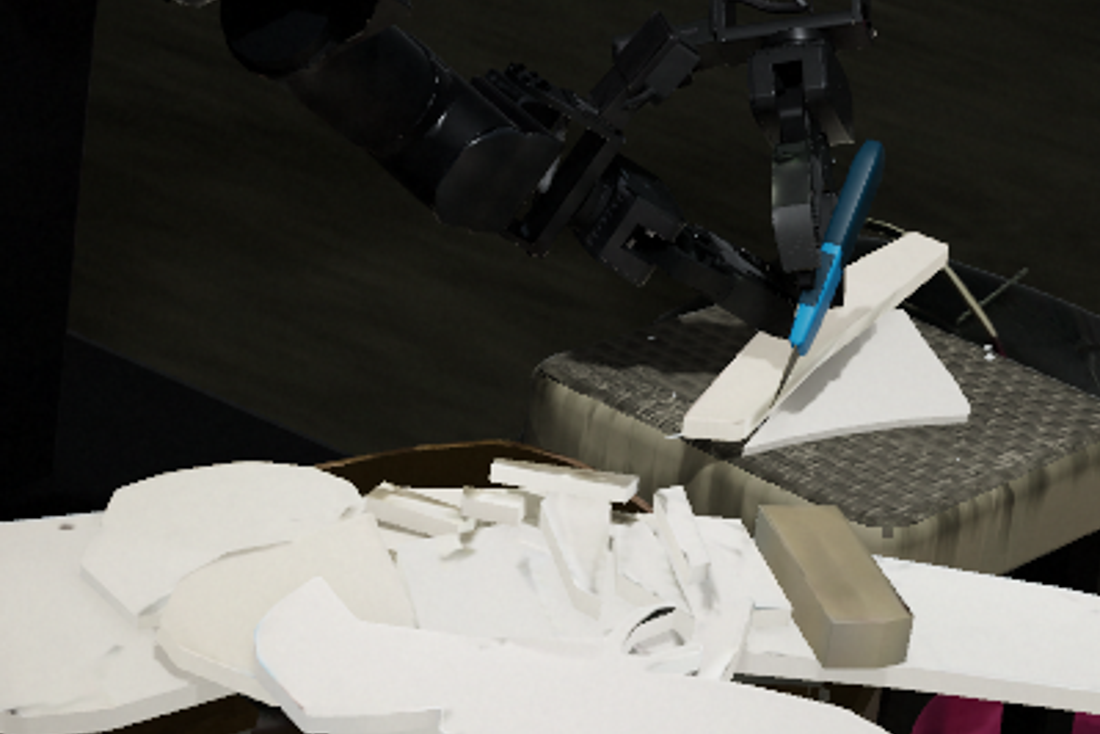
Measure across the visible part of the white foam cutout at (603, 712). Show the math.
Actual size: about 35.3 cm
Edges: (265, 689), (887, 733)
Apparent size = sqrt((887 - 265)^2 + (733 - 689)^2) = 624 px
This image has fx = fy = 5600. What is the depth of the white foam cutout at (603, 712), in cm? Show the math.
Depth = focal length * actual size / apparent size = 5600 * 35.3 / 624 = 316.8 cm
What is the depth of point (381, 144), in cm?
350.3
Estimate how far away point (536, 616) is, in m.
3.275
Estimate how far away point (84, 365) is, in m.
4.107
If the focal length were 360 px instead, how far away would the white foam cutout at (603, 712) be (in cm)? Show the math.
Depth = focal length * actual size / apparent size = 360 * 35.3 / 624 = 20.4 cm
